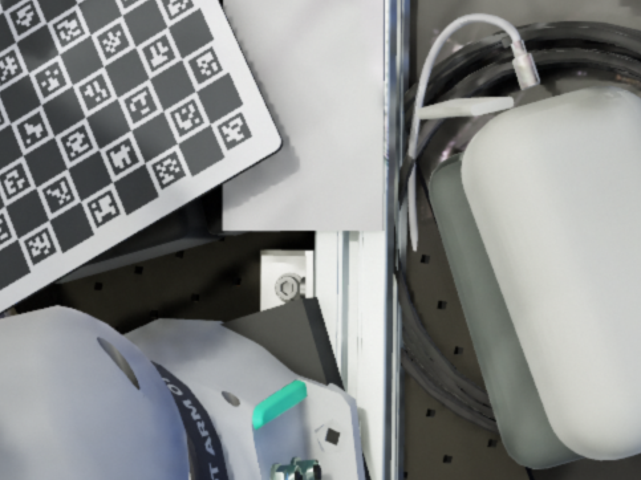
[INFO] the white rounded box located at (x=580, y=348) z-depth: 964 mm
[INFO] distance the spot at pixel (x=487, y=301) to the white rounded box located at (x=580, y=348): 78 mm
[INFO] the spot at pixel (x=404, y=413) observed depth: 1090 mm
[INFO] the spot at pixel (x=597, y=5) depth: 1074 mm
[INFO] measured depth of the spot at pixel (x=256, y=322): 1048 mm
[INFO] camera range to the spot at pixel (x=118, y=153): 1070 mm
